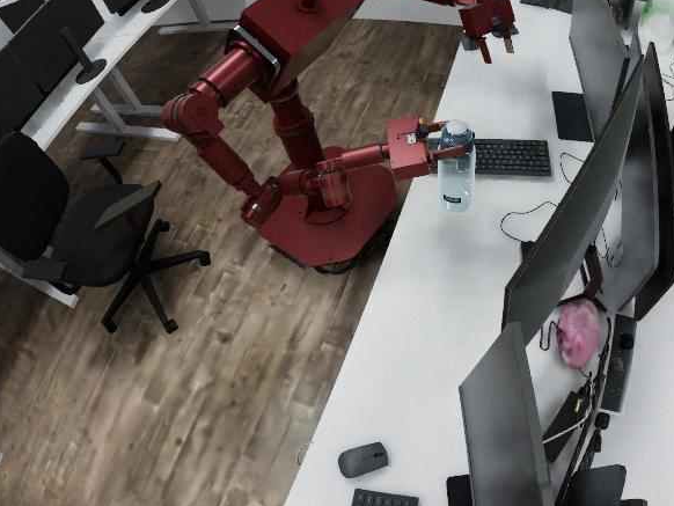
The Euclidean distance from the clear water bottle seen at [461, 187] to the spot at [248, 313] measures 1.3 metres.
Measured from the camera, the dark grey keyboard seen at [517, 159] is 1.2 metres away.
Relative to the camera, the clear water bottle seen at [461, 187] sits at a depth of 1.0 metres.
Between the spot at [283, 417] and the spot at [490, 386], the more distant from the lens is the spot at [283, 417].
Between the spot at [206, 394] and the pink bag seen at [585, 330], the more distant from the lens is the spot at [206, 394].
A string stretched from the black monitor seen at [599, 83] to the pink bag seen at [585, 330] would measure 0.6 metres.
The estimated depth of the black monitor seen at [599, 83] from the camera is 1.0 metres.
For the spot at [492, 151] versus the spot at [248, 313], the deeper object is the spot at [248, 313].
